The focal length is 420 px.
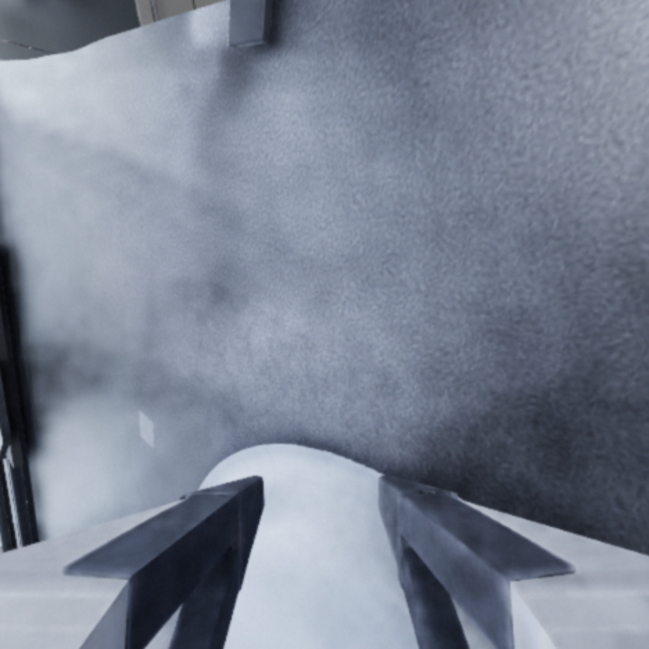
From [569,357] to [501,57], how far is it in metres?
0.07

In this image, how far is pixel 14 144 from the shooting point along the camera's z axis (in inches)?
14.17

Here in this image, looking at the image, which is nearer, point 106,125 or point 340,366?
point 340,366

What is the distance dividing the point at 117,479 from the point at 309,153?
0.965ft

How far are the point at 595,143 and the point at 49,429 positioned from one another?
20.16 inches

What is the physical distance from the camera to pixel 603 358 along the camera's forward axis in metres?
0.09

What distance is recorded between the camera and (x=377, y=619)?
0.12 meters

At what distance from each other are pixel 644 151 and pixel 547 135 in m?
0.02

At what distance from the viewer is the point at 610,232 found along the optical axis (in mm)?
89

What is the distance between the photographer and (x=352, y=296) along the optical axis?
138mm

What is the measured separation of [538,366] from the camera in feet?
0.34

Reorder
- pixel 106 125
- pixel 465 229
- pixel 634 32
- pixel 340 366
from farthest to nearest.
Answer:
pixel 106 125 > pixel 340 366 > pixel 465 229 > pixel 634 32

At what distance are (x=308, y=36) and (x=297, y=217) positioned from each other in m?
0.05

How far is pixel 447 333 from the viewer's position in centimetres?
11.7

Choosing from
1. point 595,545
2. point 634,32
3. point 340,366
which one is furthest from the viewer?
point 340,366

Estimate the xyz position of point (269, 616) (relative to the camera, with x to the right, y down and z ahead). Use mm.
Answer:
(-22, 118, 163)

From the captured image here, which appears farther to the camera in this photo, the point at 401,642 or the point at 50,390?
the point at 50,390

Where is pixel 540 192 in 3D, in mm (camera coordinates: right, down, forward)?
(49, -30, 97)

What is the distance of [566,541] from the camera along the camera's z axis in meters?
0.06

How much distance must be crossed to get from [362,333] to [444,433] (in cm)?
4.0

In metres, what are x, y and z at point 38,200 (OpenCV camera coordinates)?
(-0.230, -0.098, 0.341)

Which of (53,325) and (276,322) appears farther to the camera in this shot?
(53,325)

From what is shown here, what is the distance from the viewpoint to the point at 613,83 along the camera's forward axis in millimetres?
86
